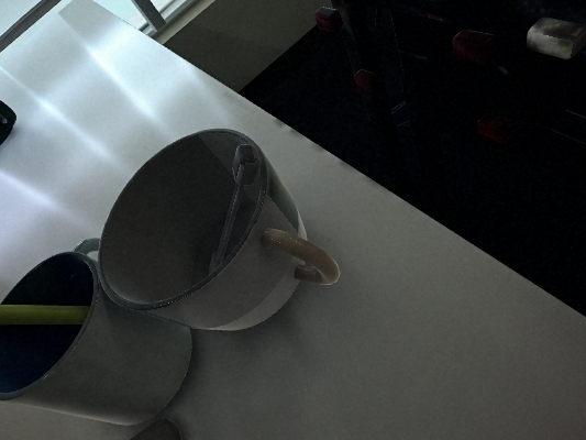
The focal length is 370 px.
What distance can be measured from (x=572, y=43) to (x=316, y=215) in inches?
9.75

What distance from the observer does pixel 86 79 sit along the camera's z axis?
0.705m

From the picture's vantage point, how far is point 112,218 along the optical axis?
25.4 centimetres

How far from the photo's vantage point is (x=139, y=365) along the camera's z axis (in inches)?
9.32

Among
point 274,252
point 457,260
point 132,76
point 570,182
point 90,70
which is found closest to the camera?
point 274,252

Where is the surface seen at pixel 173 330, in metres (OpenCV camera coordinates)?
(-0.089, 0.082, 0.268)

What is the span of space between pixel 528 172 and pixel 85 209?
1201 millimetres

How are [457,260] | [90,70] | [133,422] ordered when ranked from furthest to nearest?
[90,70] > [133,422] > [457,260]

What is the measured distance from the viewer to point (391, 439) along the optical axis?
20.5cm

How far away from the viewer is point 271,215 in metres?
0.205

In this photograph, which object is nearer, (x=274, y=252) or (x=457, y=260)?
(x=274, y=252)

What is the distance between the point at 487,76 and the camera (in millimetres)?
618

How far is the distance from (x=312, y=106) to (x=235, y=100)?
1335 mm

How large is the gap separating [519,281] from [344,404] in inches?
5.02

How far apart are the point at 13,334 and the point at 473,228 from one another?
3.727 ft

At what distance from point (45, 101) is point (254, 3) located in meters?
1.154

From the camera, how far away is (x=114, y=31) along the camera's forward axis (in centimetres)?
78.7

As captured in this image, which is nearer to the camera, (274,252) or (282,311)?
(274,252)

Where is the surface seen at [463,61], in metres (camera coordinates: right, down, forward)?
(0.289, -0.270, 0.632)

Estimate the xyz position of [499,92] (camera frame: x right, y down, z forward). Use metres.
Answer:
(0.346, -0.213, 0.625)

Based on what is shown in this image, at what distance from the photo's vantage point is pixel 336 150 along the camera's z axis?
1506mm

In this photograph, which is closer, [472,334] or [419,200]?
[472,334]

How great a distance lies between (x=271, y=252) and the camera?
20.9 cm
